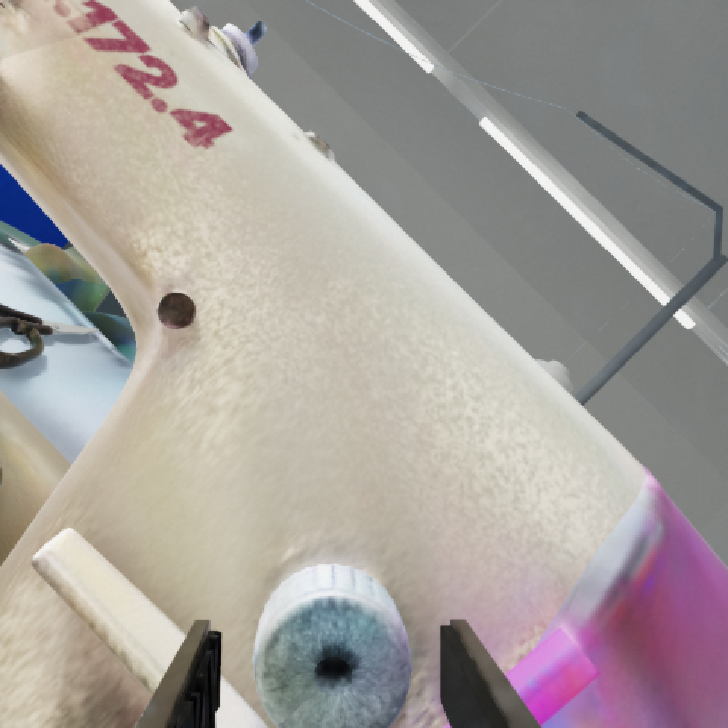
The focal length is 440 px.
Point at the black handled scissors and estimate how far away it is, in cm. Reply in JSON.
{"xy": [6, 314], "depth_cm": 36.0}
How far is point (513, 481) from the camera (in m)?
0.14
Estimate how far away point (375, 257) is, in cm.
14.9
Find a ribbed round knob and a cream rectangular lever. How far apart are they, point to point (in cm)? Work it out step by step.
Ribbed round knob: at (323, 640), depth ≈ 11.3 cm
Cream rectangular lever: at (106, 596), depth ≈ 11.8 cm
Gap across the image ≈ 5.9 cm
Depth gap = 11.8 - 11.3 = 0.5 cm
Straight-line distance = √(gap across the image² + depth gap²) = √(5.9² + 0.5²) = 5.9 cm
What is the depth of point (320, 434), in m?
0.14
